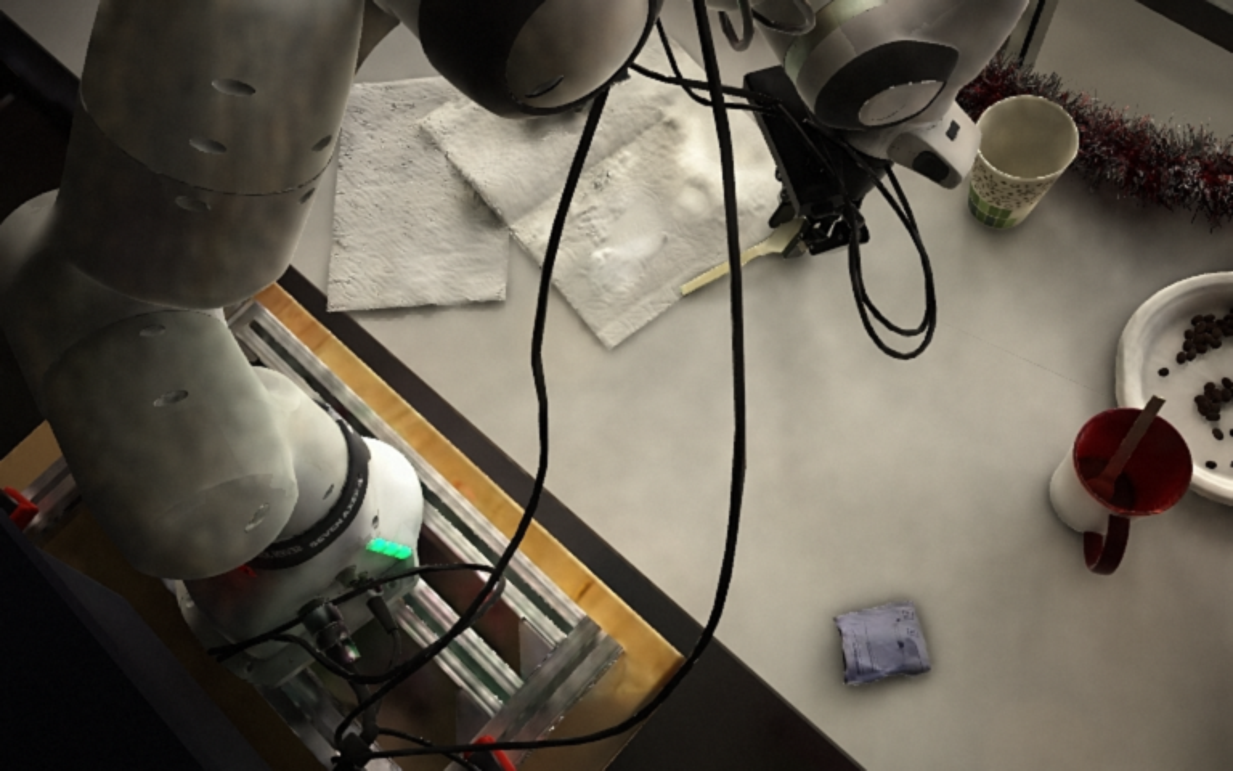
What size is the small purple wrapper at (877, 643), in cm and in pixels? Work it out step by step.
Real size ≈ 7.1 cm
Edges: (843, 650), (922, 636)
Size in the image = √((922 − 843)² + (650 − 636)²) = 80 px
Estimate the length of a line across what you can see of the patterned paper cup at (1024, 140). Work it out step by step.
Real size ≈ 12.7 cm
Edges: (968, 208), (1056, 102)
Size in the image = √((1056 − 968)² + (208 − 102)²) = 138 px
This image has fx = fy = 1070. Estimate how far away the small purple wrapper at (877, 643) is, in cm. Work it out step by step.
Depth = focal length × real size ÷ size in the image = 1070 × 7.1 ÷ 80 = 95.0 cm
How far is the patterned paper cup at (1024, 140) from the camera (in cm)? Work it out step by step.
Depth = focal length × real size ÷ size in the image = 1070 × 12.7 ÷ 138 = 98.5 cm
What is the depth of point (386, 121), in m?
1.169
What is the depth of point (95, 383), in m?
0.556
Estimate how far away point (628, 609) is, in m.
0.920
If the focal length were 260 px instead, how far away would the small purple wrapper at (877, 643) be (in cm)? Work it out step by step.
Depth = focal length × real size ÷ size in the image = 260 × 7.1 ÷ 80 = 23.1 cm
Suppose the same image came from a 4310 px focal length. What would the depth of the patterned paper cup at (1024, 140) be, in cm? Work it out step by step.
Depth = focal length × real size ÷ size in the image = 4310 × 12.7 ÷ 138 = 396.6 cm
